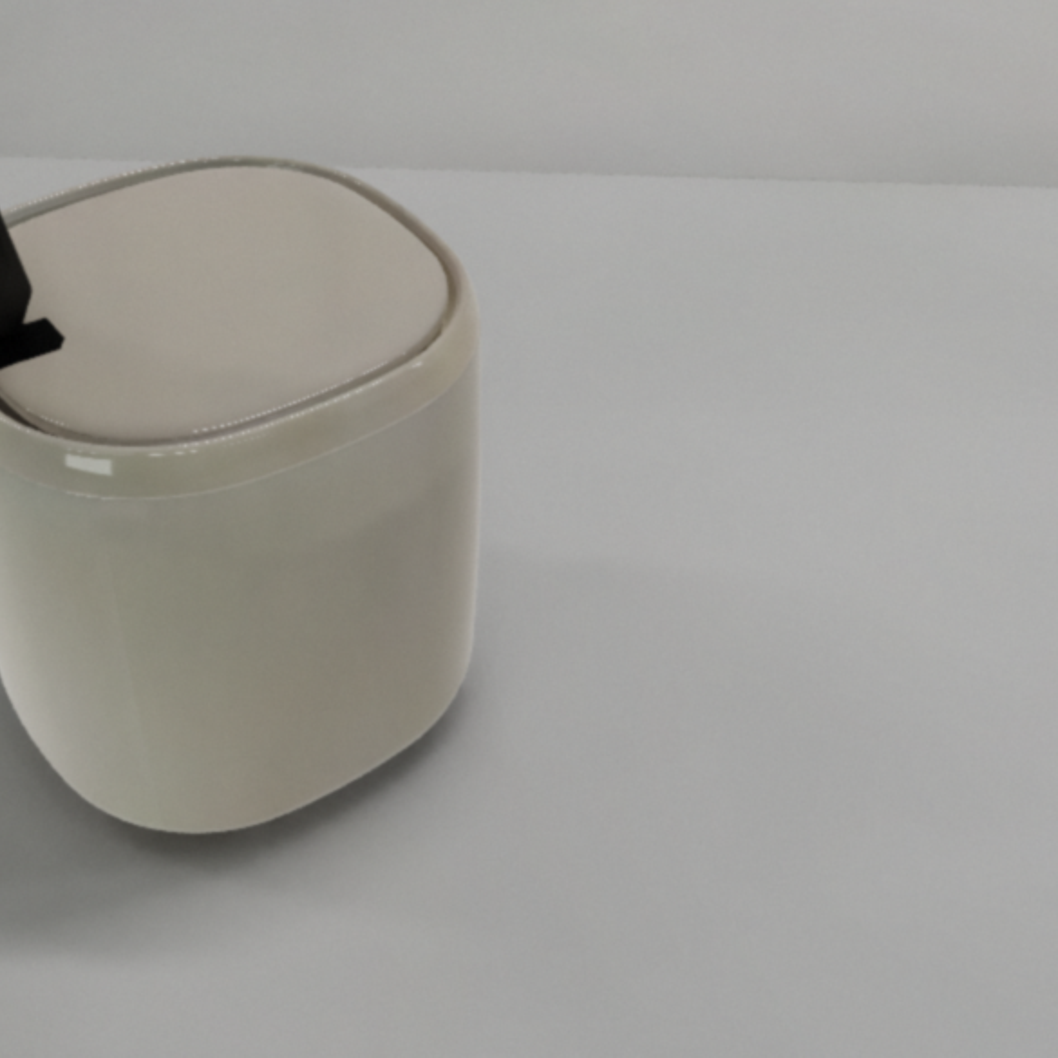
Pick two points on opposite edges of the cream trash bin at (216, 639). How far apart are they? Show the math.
Physical span ≈ 17.8 cm
Edges: (153, 166), (311, 801)
Span in the image = √((311 − 153)² + (801 − 166)²) = 654 px
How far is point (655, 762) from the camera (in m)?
0.489
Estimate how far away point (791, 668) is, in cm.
52.3
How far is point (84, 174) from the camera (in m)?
0.754
